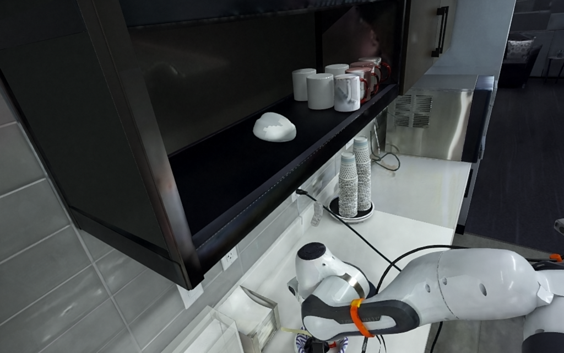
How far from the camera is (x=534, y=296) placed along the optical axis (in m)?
0.423

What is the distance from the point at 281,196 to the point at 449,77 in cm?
187.5

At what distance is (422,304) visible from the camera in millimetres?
503

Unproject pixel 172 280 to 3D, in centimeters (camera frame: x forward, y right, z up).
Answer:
(45.1, -16.1, -15.2)

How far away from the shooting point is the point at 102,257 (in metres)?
0.661

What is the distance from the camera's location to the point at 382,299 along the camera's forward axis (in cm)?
53.8

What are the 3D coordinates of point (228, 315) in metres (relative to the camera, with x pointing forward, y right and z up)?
(0.988, -0.172, -0.443)

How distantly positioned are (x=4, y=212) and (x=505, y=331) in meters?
2.373

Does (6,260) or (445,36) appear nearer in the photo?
(6,260)

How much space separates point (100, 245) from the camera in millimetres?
654

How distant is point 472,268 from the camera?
0.458 metres

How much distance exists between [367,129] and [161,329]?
1.641 meters

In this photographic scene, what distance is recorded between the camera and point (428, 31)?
1.362 metres

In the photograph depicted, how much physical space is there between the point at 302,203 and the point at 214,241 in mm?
980

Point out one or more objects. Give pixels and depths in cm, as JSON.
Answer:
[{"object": "wall cabinet door", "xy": [421, 35], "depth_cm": 124.6}, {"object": "mug", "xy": [351, 85], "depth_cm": 86.7}]

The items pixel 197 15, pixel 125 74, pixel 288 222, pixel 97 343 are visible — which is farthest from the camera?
pixel 288 222

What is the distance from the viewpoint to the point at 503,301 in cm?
42.8

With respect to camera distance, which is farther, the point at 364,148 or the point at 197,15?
the point at 364,148
